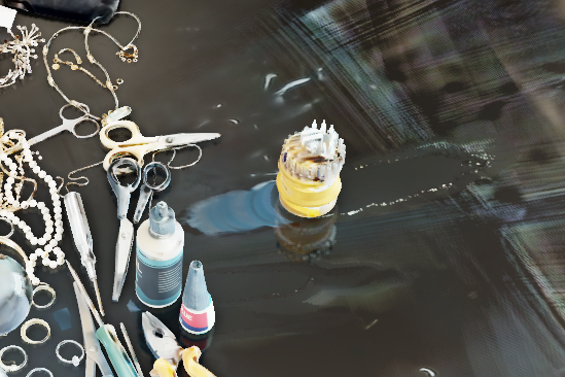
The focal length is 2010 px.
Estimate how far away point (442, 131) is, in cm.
184.8
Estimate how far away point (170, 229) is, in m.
1.648
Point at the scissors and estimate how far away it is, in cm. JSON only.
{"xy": [121, 259], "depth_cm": 174.2}
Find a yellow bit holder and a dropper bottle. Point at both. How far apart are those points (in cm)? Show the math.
Yellow bit holder: at (305, 159), depth ≈ 172.9 cm
Dropper bottle: at (168, 274), depth ≈ 168.1 cm
Offset across the image ≈ 15.2 cm
Depth offset = 172.9 − 168.1 = 4.8 cm
Total distance = √(offset across the image² + depth offset²) = √(15.2² + 4.8²) = 15.9 cm
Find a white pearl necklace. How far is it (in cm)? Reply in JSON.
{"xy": [61, 262], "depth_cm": 173.8}
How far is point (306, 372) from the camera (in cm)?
168.4
